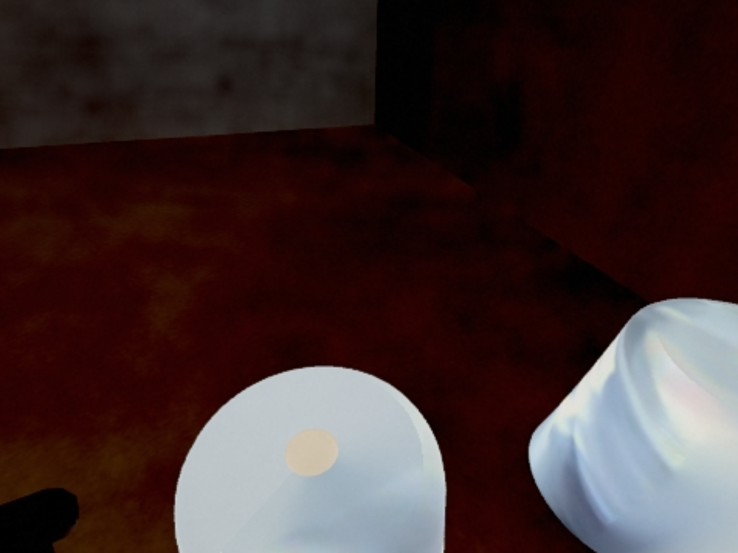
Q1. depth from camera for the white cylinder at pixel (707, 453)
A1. ~8.8 cm

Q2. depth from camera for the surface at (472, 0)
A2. ~41.5 cm

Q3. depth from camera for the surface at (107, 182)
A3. ~46.2 cm

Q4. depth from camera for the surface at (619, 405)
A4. ~10.8 cm

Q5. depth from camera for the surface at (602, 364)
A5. ~12.1 cm

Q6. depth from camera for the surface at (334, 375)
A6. ~10.6 cm

